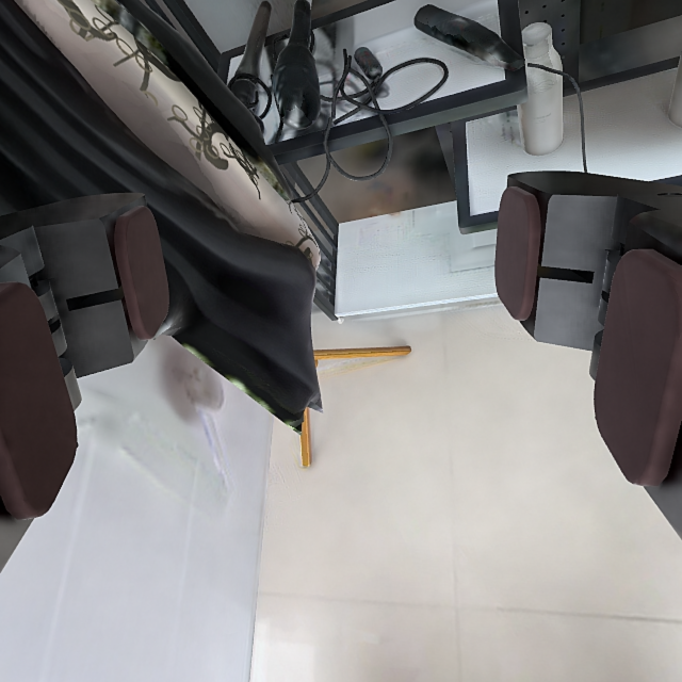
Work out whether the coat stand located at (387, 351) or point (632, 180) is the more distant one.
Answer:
coat stand located at (387, 351)
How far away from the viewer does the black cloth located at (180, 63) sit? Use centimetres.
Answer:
57.0
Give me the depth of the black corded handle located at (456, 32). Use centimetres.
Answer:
76.8
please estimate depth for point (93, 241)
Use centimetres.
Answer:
10.6
